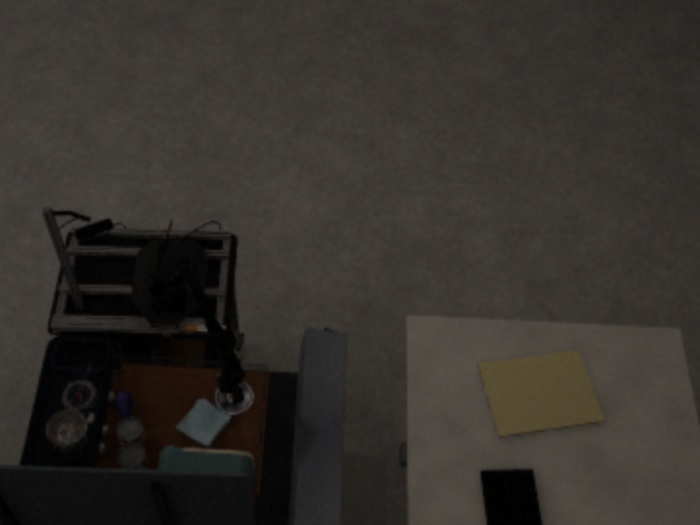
In this picture, how far from the camera is the black keyboard located at [518, 512]?
2.26m
In this picture, how far from the camera is the blue cloth located at [200, 419]?
2.39m
In this picture, how far from the camera is the spot at pixel [569, 481]?
2.33m
In this picture, how far from the camera is the spot at pixel [97, 369]?
2.42m
In this picture, how far from the camera is the spot at pixel [82, 301]?
2.61m
In this picture, how far from the camera is the spot at pixel [689, 390]?
2.49m
How far back from the lens is the spot at pixel [156, 444]?
2.36m
